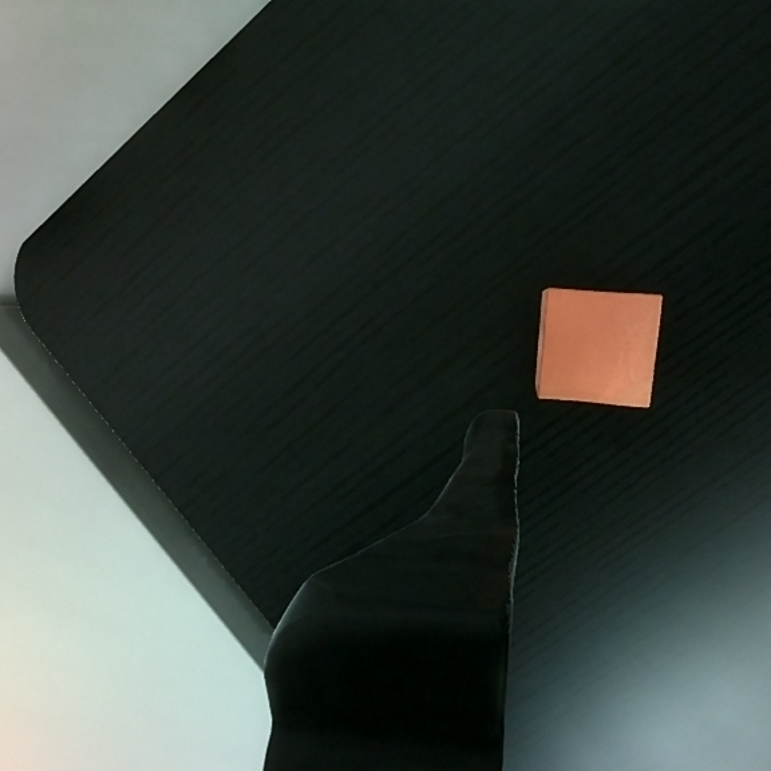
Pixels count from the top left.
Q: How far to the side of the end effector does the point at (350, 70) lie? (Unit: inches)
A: Best guess: 3.8 inches left.
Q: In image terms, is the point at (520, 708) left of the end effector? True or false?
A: true
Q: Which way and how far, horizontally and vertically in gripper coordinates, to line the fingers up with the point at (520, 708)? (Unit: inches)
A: It's 1.0 inches left and 6.0 inches down in the gripper's frame.
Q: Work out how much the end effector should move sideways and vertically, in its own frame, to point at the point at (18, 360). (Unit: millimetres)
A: Shift 232 millimetres left and 30 millimetres down.
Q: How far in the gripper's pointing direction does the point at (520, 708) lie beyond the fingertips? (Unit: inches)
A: Something like 1.8 inches.
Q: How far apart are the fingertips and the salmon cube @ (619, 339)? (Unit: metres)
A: approx 0.064 metres
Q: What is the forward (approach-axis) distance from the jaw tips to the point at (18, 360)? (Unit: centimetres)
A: 9.4 centimetres ahead.
